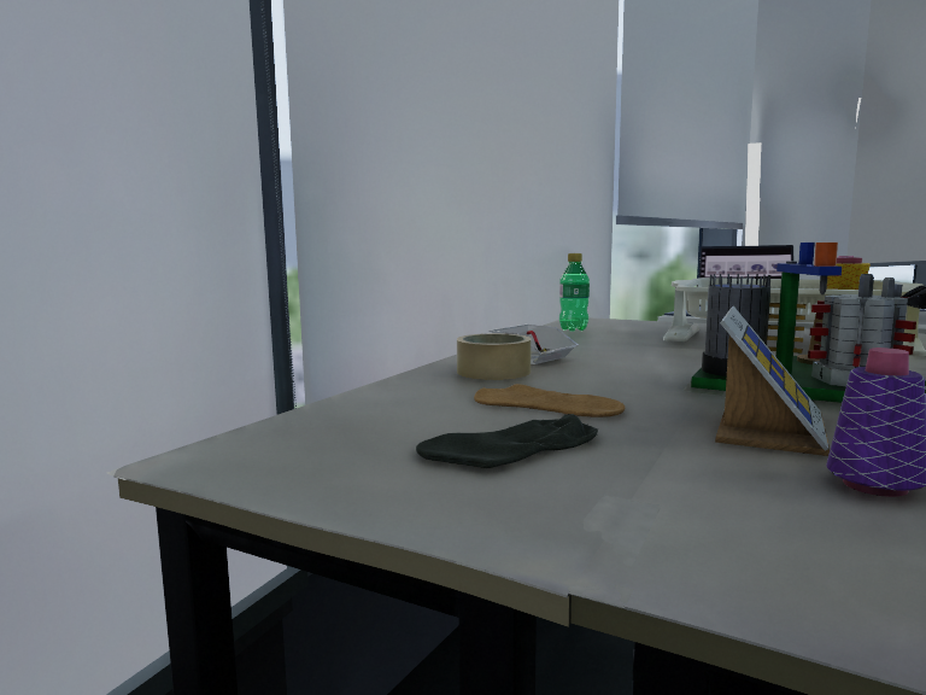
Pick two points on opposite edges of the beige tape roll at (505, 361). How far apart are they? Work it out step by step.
Physical size ≈ 10.2 cm
Edges: (457, 356), (530, 356)
Apparent size = 530 - 457 = 73 px
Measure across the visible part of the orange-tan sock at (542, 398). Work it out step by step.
Physical size ≈ 17.7 cm
Edges: (477, 391), (624, 409)
Apparent size = sqrt((624 - 477)^2 + (409 - 391)^2) = 148 px
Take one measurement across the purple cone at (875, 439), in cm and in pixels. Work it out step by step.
Physical size ≈ 10.7 cm
Edges: (875, 347), (875, 494)
Apparent size = 494 - 347 = 147 px
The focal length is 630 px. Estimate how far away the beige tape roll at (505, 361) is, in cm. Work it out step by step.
Distance = focal length * physical size / apparent size = 630 * 10.2 / 73 = 88.0 cm
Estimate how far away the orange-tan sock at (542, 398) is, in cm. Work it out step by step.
Distance = focal length * physical size / apparent size = 630 * 17.7 / 148 = 75.3 cm
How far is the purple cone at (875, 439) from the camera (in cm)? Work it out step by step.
Distance = focal length * physical size / apparent size = 630 * 10.7 / 147 = 45.9 cm
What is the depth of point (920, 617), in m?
0.311
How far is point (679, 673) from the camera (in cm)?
33.4
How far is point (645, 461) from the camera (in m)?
0.535
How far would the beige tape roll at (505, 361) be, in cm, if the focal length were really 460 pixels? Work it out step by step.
Distance = focal length * physical size / apparent size = 460 * 10.2 / 73 = 64.3 cm
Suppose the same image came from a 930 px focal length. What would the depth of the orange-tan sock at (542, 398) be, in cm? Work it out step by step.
Distance = focal length * physical size / apparent size = 930 * 17.7 / 148 = 111.2 cm
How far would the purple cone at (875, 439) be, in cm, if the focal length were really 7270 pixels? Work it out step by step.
Distance = focal length * physical size / apparent size = 7270 * 10.7 / 147 = 529.2 cm
